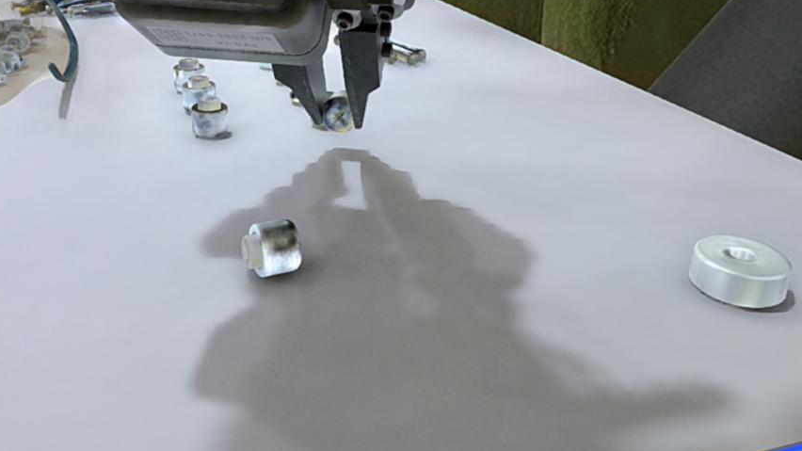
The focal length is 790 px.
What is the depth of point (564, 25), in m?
1.381
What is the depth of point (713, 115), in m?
0.634
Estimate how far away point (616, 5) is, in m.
1.288
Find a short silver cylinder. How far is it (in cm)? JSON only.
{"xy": [279, 260], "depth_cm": 21.6}
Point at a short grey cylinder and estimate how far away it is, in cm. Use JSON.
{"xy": [770, 270], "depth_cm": 21.0}
